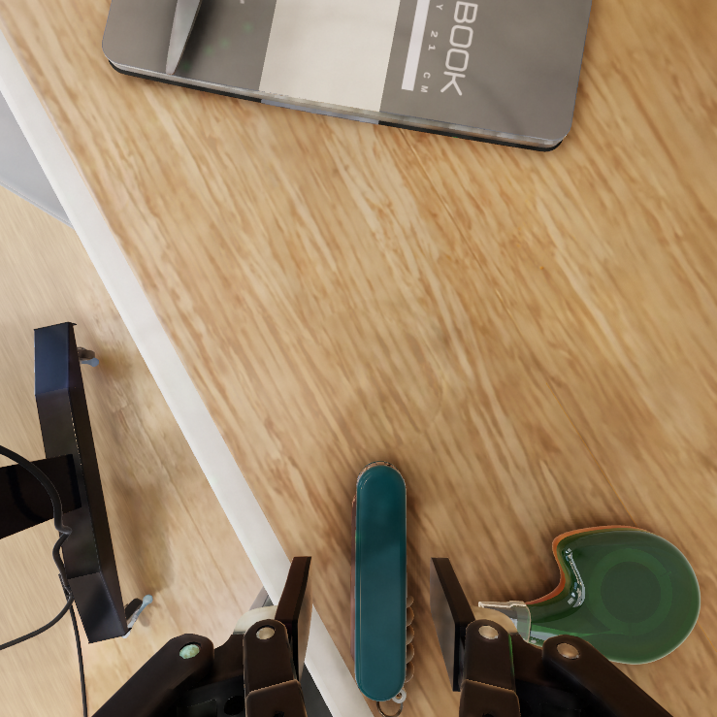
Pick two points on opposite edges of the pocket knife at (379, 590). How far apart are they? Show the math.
True size ≈ 2.2 cm
Opposite edges: (350, 590), (406, 590)
Size in the image = 406 - 350 = 56 px
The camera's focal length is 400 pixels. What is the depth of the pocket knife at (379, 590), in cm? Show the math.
Depth = focal length · true size / size in the image = 400 · 2.2 / 56 = 15.7 cm
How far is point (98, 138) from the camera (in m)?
0.184
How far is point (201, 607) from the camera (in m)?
0.882
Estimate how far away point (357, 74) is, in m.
0.178
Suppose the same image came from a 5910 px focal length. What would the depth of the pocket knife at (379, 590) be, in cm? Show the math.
Depth = focal length · true size / size in the image = 5910 · 2.2 / 56 = 232.2 cm
